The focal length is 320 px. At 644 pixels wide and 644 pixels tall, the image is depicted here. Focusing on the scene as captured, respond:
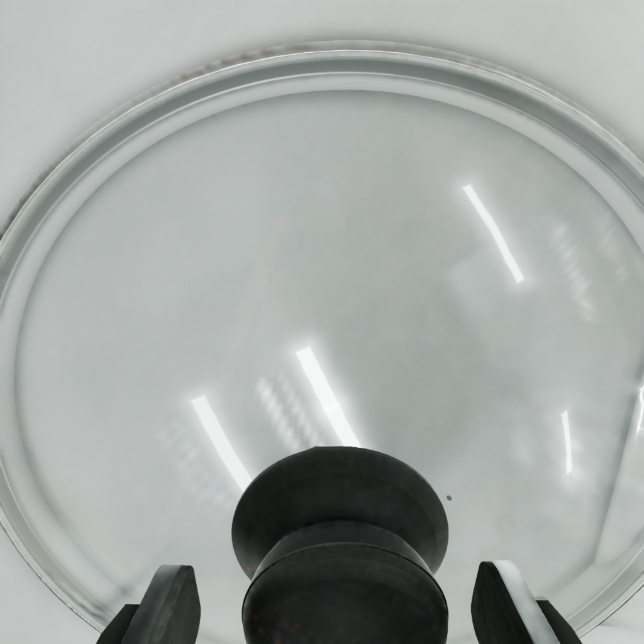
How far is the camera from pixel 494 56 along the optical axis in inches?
3.31

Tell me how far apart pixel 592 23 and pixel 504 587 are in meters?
0.14

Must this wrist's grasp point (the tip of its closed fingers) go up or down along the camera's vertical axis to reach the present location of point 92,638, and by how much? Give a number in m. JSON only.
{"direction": "down", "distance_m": 0.087}

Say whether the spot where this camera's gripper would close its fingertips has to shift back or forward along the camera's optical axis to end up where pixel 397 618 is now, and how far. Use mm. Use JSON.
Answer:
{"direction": "back", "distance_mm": 24}

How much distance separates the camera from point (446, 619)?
6.6 centimetres

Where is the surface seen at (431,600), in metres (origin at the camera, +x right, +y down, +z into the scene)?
(0.022, 0.055, 0.063)

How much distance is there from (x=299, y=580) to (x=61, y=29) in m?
0.14

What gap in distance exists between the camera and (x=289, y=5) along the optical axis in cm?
8.1

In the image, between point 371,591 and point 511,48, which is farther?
point 511,48

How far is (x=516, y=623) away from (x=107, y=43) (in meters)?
0.16

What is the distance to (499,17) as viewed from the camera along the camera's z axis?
82mm

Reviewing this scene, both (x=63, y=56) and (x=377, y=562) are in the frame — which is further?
(x=63, y=56)

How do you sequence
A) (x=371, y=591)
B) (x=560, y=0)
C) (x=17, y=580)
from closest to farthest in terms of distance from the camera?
(x=371, y=591)
(x=560, y=0)
(x=17, y=580)

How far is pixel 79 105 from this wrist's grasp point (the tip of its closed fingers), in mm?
140

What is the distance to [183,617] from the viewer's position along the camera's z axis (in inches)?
2.69

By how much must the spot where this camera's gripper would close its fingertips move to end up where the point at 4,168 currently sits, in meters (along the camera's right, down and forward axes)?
(-0.096, -0.106, 0.009)

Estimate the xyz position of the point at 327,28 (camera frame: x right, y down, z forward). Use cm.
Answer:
(0.2, -7.6, 8.2)

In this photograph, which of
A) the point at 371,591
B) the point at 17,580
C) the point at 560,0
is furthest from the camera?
the point at 17,580

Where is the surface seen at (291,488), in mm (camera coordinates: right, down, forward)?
(-8, 41, 79)

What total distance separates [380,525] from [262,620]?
30 mm

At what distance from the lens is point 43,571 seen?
0.12 m

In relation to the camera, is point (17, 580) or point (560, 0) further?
point (17, 580)

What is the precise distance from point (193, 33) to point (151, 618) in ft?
0.44

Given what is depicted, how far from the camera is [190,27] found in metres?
0.08

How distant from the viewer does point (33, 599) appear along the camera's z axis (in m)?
0.14

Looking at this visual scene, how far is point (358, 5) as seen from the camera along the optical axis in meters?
0.08

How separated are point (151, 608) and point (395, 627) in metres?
0.05
